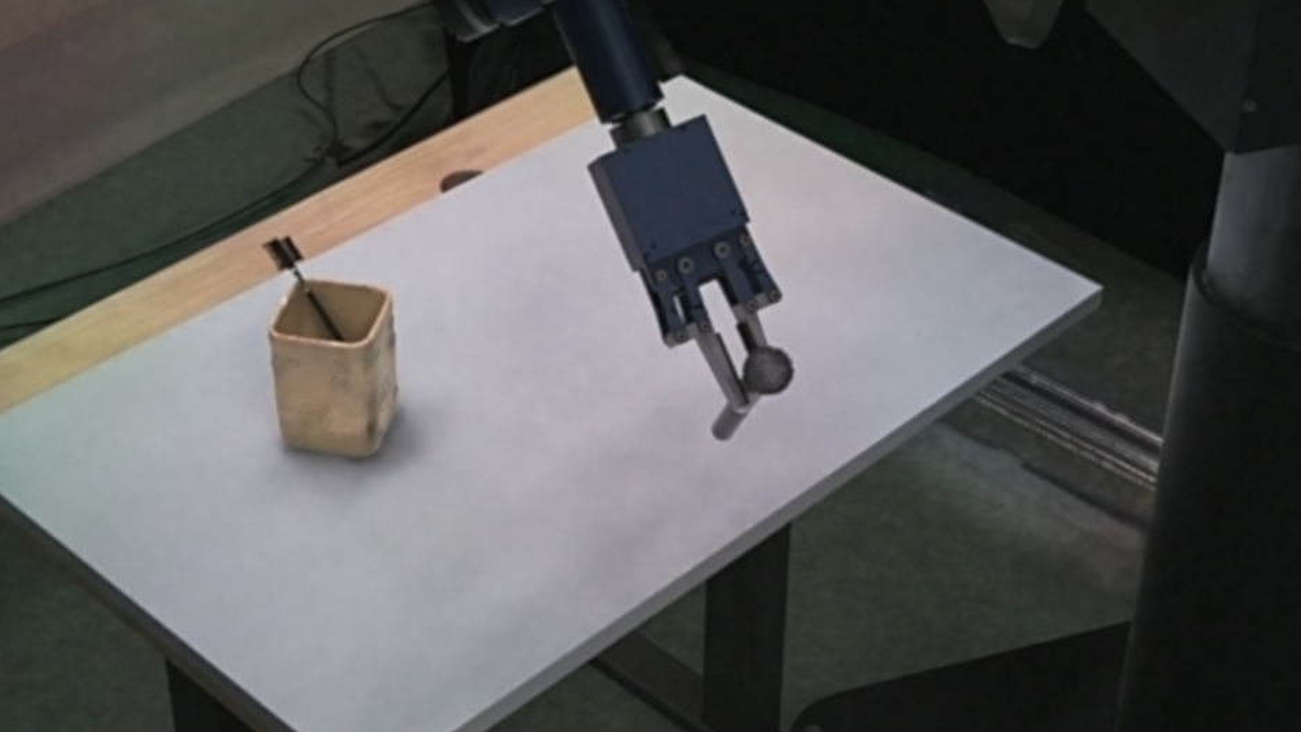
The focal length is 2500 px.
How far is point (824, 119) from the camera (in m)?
3.63
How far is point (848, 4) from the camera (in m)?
3.50
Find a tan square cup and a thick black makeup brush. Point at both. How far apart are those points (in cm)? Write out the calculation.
Tan square cup: at (342, 413), depth ≈ 187.9 cm
Thick black makeup brush: at (777, 366), depth ≈ 167.3 cm
Offset in the image plane ≈ 32.2 cm
Depth offset = 187.9 - 167.3 = 20.6 cm
Total distance = √(offset in the image plane² + depth offset²) = √(32.2² + 20.6²) = 38.2 cm
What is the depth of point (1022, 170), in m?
3.42
